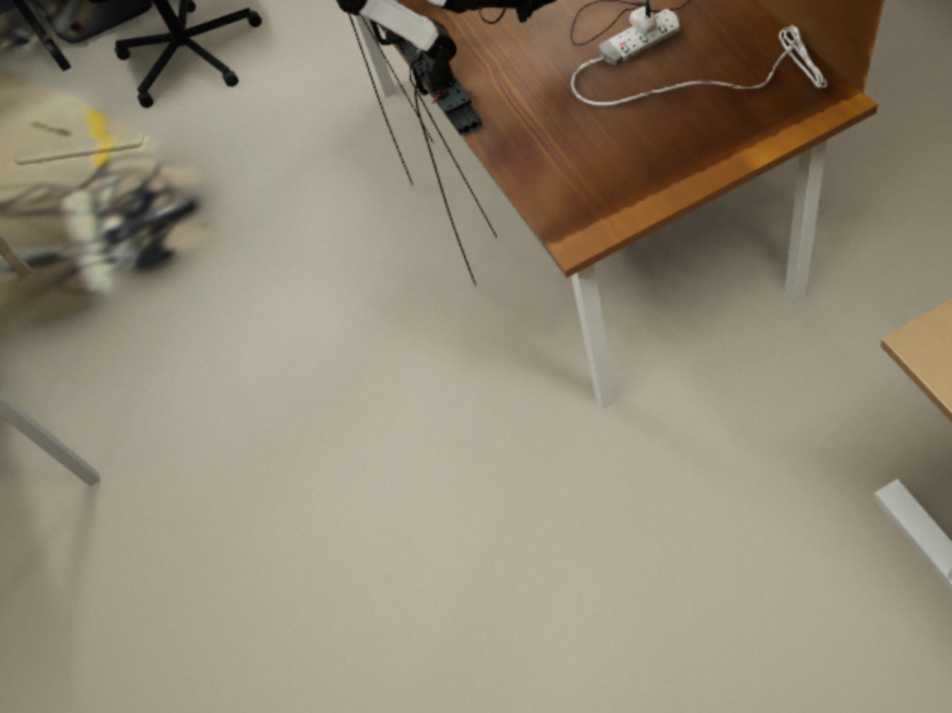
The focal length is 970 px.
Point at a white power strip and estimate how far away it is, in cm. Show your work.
Location: (616, 47)
Edges: (603, 57), (677, 17)
Size in the image = √((677 - 603)² + (57 - 17)²) = 84 px
True size ≈ 20.8 cm
Distance = focal length · true size / size in the image = 970 · 20.8 / 84 = 240.2 cm
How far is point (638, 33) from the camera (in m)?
2.343
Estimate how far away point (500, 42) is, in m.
2.436
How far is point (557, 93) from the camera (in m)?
2.318
